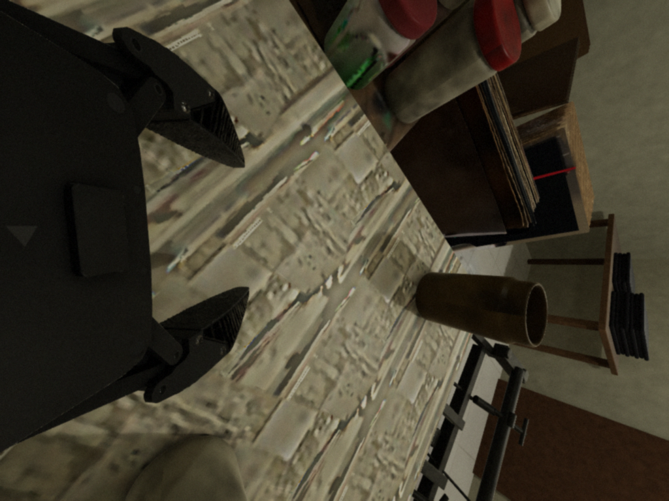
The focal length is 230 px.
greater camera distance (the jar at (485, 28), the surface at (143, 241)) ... jar at (485, 28)
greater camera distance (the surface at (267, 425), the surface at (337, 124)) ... surface at (337, 124)
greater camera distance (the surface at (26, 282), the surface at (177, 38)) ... surface at (177, 38)
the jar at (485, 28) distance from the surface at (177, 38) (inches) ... 13.3
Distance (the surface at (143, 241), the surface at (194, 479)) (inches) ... 8.0
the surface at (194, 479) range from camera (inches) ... 6.6
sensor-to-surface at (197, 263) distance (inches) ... 8.4
